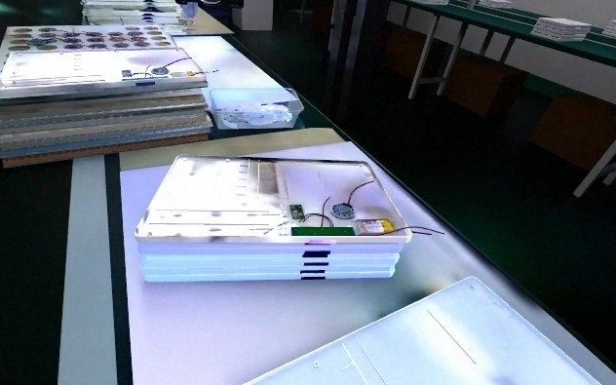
Does the clear plastic tub located at <256, 119> or the beige cardboard sheet located at <163, 156> sit farther from the camera? -> The clear plastic tub.
Does the white plastic panel located at <96, 66> or point <173, 8> sit farther from the camera? -> Point <173, 8>.
Does point <157, 62> or the grey rail located at <92, 250> sit farther from the camera? -> Point <157, 62>.
Does point <506, 300> or point <133, 364> sit farther from the camera? -> Point <506, 300>.
Does the silver battery located at <362, 223> or point <169, 176> sit farther from the camera? -> Point <169, 176>.
Does point <496, 296> or point <461, 367> sit farther from the camera? -> Point <496, 296>.
